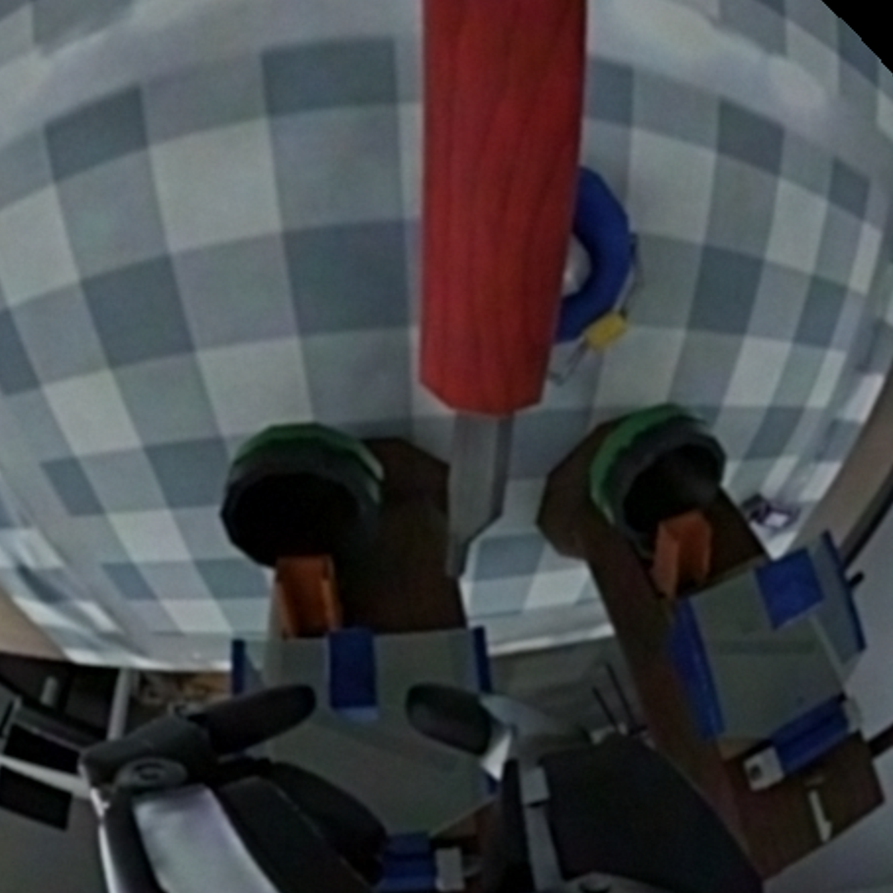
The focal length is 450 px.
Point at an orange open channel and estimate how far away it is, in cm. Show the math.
Pixel: (317, 604)
Endpoints: (277, 600), (336, 588)
Size in the image = √((336 − 277)² + (600 − 588)²) = 60 px
Physical size ≈ 2.4 cm
Depth = focal length × physical size / size in the image = 450 × 2.4 / 60 = 18.0 cm
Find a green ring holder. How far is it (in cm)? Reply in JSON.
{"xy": [280, 435], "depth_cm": 16.4}
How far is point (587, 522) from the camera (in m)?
0.261
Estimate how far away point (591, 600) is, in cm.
39.7
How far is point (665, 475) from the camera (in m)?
0.206
